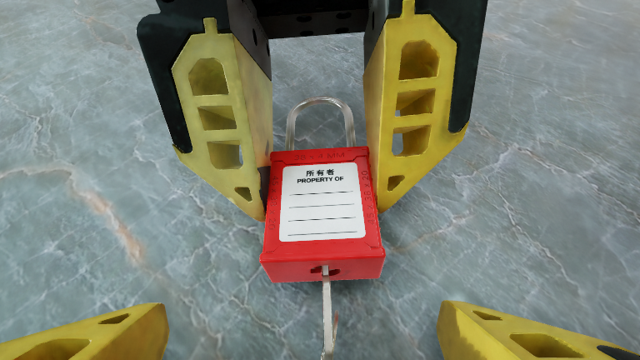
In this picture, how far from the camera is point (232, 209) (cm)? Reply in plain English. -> The camera is separated from point (232, 209) by 14.2cm.
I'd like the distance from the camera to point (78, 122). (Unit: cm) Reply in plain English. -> Seen from the camera, point (78, 122) lies at a depth of 17.8cm.
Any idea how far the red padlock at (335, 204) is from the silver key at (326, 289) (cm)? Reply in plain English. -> The 3D distance between the red padlock at (335, 204) and the silver key at (326, 289) comes to 2.8cm.
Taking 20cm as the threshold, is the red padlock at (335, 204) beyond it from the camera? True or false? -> False
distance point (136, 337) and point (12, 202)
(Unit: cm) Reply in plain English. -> Going straight from point (136, 337) to point (12, 202) covers 12.8cm.
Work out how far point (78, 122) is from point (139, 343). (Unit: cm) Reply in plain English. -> The Euclidean distance from point (78, 122) to point (139, 343) measures 15.9cm.
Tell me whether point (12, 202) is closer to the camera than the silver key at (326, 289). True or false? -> False
